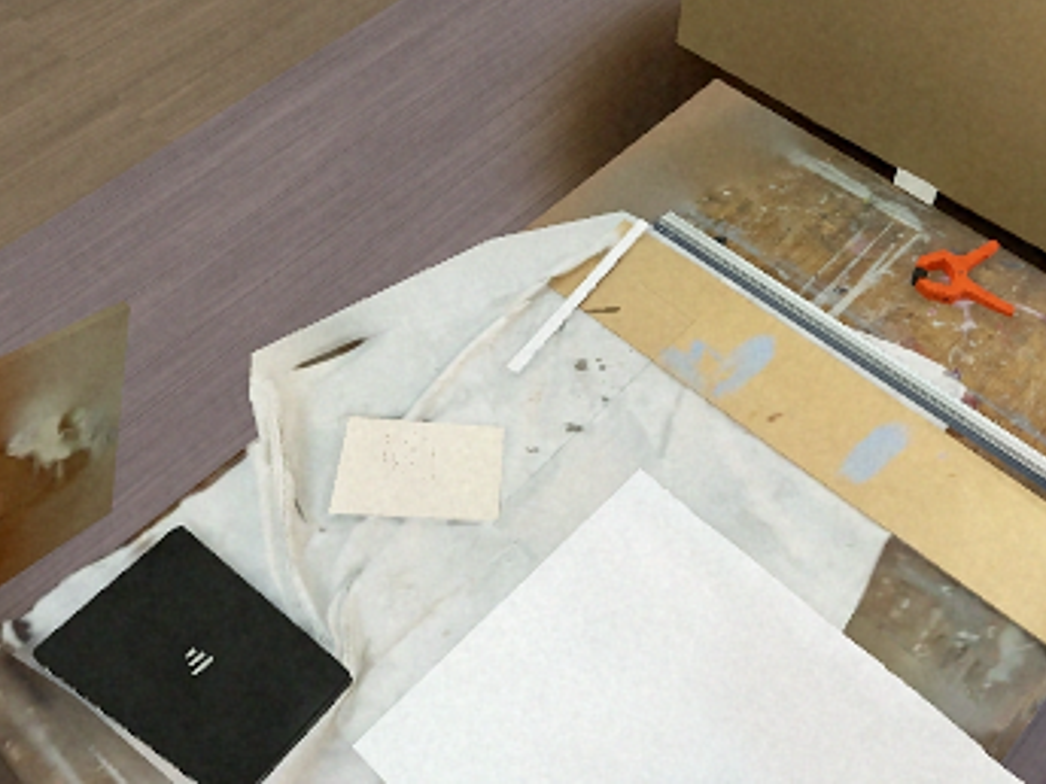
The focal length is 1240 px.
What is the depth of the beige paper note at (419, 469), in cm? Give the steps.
Physical size ≈ 22.2 cm
Edge pixels: (341, 464), (501, 475)
Size in pixels = √((501 - 341)² + (475 - 464)²) = 160 px
Depth = focal length · physical size / size in pixels = 1240 · 22.2 / 160 = 172.1 cm
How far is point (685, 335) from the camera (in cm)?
186.0
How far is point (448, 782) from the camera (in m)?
1.46
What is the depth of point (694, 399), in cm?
179.4
